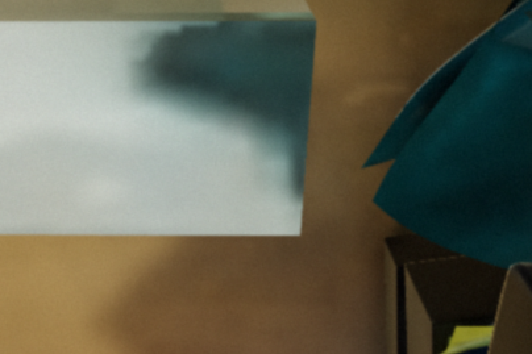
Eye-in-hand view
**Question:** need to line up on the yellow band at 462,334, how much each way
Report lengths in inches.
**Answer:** 3.0 inches right / 2.4 inches down

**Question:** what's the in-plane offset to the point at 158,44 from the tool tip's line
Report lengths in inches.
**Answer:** 0.5 inches right / 0.5 inches up

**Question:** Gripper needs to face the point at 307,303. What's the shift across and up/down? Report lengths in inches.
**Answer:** 2.2 inches right / 3.8 inches down

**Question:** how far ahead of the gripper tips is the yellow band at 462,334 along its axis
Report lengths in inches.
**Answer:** Approximately 2.2 inches

